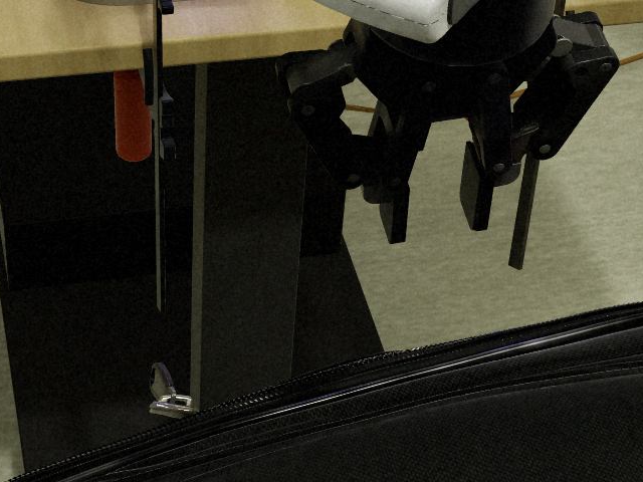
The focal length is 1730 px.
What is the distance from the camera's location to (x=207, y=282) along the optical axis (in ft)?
4.60

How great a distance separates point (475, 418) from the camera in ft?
2.23

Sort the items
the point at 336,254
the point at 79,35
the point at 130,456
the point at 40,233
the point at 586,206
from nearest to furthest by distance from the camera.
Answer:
the point at 130,456 < the point at 79,35 < the point at 40,233 < the point at 336,254 < the point at 586,206

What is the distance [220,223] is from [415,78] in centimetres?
71.1

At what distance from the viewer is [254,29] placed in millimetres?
1111

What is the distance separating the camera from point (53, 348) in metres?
1.76

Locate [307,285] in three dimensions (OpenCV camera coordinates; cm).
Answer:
(-1.5, 4.8, 185.5)

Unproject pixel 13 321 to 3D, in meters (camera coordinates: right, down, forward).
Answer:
(-0.318, 0.084, 1.787)

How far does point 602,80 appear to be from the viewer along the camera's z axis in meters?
0.69

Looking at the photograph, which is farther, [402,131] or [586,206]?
[586,206]

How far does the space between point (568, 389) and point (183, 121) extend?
1.24 meters

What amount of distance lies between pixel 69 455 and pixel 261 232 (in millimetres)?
403

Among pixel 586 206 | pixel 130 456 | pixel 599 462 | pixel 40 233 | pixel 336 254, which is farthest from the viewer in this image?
pixel 586 206

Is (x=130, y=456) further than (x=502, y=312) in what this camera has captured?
No

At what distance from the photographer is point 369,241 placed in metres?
2.07

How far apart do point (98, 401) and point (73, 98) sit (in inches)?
14.85

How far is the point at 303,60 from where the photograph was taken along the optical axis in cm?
67.2

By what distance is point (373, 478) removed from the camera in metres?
0.66

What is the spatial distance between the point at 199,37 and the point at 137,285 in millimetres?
766

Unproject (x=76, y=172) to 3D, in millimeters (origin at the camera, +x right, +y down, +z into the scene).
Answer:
(-258, -72, 1822)

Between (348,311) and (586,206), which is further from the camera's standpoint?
(586,206)

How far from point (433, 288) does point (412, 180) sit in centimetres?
19.9

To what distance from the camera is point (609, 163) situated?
220.8 cm
